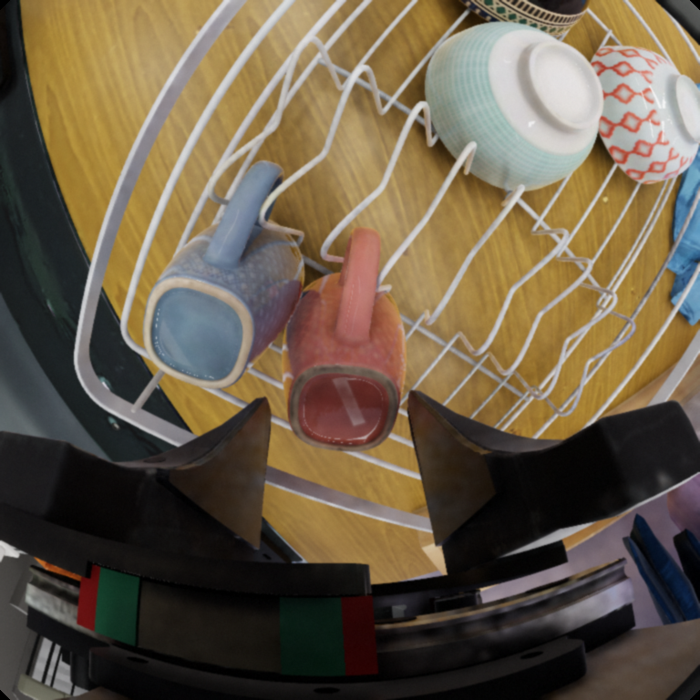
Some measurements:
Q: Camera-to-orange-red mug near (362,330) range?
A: Its depth is about 0.132 metres.
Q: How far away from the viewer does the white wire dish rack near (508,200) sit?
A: Roughly 0.159 metres from the viewpoint.
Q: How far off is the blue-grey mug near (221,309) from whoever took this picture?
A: 0.110 metres or so.
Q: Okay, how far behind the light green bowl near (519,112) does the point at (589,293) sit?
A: 0.127 metres behind.
